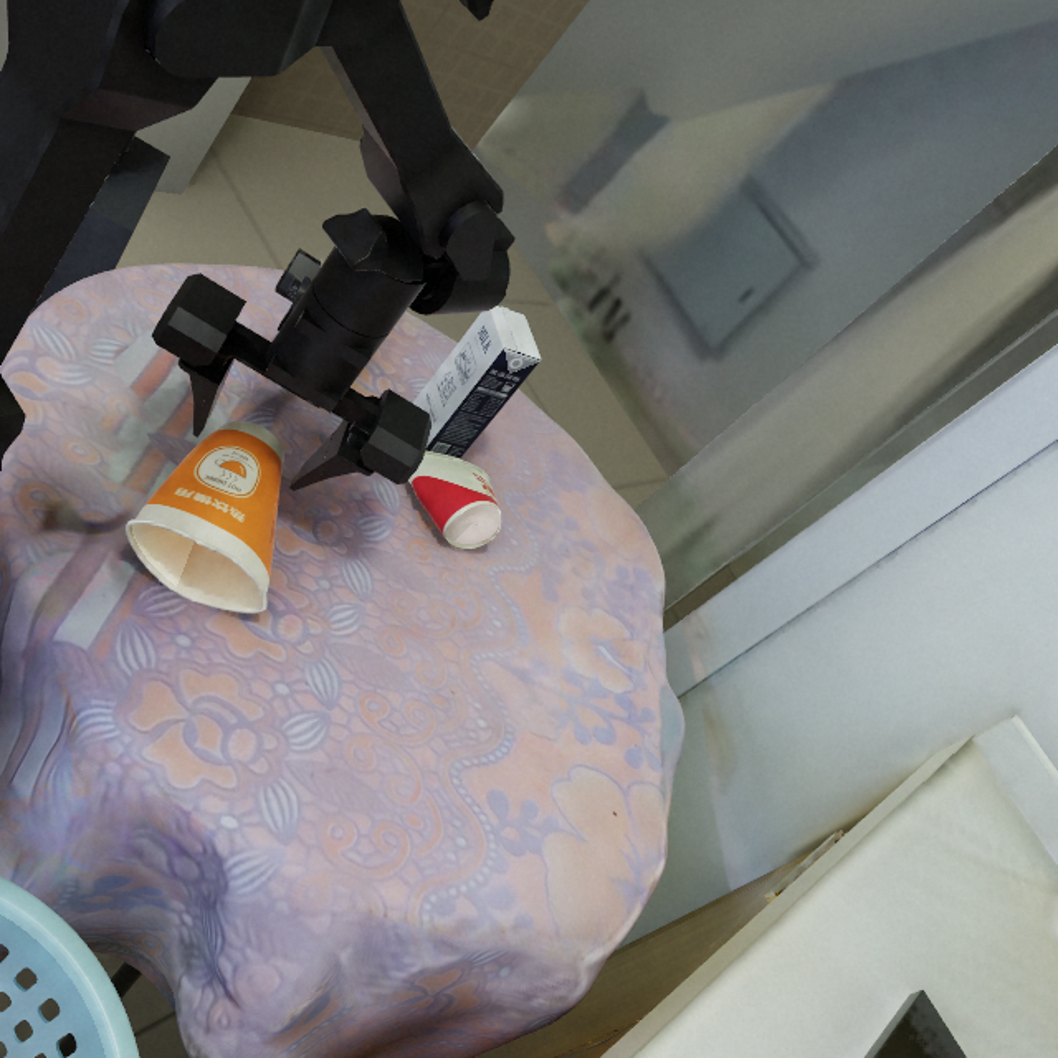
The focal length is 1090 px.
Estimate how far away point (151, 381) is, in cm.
81.0
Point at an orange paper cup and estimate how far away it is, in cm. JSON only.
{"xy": [204, 554], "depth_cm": 73.6}
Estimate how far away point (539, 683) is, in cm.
86.5
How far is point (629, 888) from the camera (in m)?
0.794
